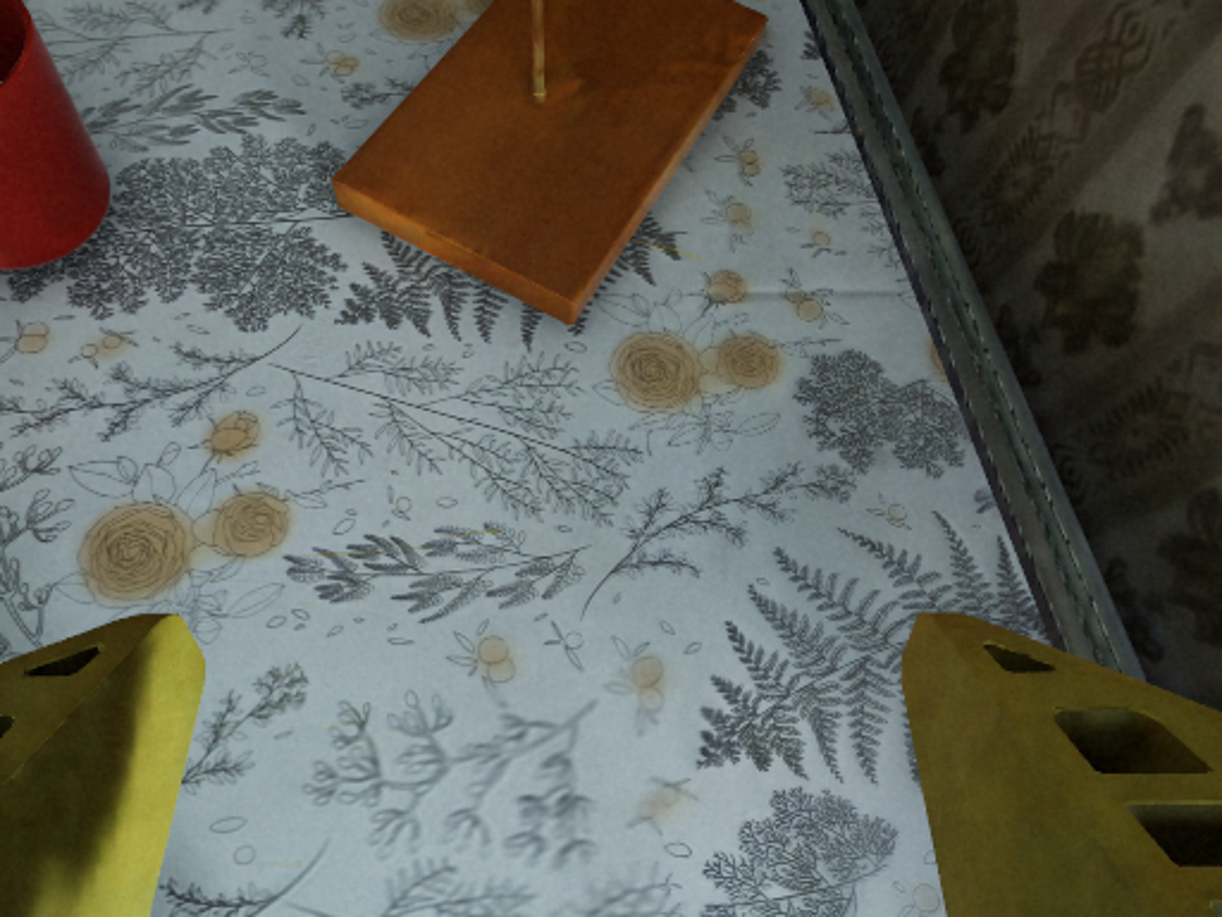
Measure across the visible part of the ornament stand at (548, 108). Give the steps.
Actual span ≈ 12.7 cm
Edge pixels: (453, 44), (665, 187)
Apparent span = √((665 - 453)² + (187 - 44)²) = 256 px
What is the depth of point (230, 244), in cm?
37.9
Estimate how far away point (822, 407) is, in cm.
37.9
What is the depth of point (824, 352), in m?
0.392
